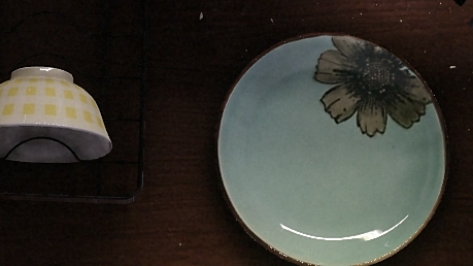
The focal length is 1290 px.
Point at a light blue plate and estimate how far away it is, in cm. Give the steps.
Position in the image: (295, 177)
Edges: (213, 148), (449, 148)
Span in pixels = 449 - 213 = 236 px
Actual span ~ 20.0 cm
Depth = focal length * actual span / span in pixels = 1290 * 20.0 / 236 = 109.3 cm
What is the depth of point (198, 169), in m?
1.09
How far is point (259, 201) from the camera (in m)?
1.08
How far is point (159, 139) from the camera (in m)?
1.09
